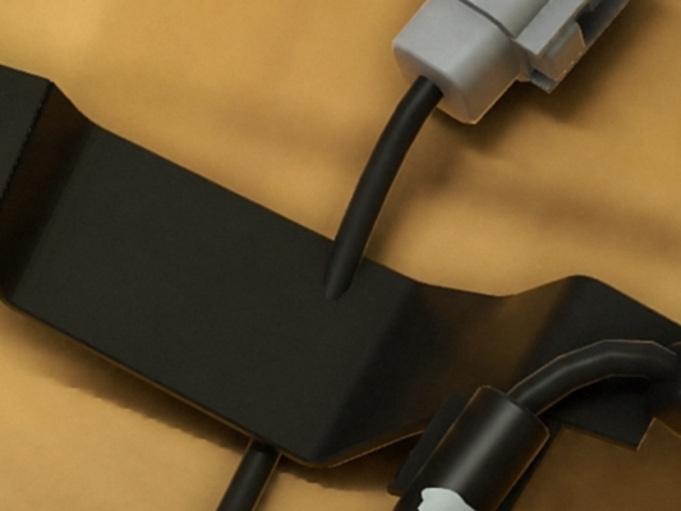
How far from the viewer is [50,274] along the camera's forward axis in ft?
1.548

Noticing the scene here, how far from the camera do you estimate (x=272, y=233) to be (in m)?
0.481

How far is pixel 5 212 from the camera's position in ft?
1.532

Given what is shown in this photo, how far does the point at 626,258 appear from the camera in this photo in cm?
48.4

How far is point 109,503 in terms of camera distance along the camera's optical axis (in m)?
0.480

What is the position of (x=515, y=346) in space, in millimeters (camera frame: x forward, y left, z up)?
(455, -20, -10)

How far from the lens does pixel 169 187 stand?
1.574 ft

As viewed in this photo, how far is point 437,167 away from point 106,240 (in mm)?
43

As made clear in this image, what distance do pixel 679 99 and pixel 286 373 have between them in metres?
0.060

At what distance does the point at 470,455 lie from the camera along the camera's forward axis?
44.0 cm

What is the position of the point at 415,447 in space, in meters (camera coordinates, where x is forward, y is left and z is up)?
(0.448, -0.008, -0.021)

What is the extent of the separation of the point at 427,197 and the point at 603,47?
0.029 m

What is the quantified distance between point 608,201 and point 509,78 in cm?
1.9

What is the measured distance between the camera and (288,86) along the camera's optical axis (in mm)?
496

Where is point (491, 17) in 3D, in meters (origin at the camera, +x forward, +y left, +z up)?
(0.476, -0.018, 0.028)

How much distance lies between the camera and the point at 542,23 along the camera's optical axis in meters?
0.477

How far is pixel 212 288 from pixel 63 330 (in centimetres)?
1.9
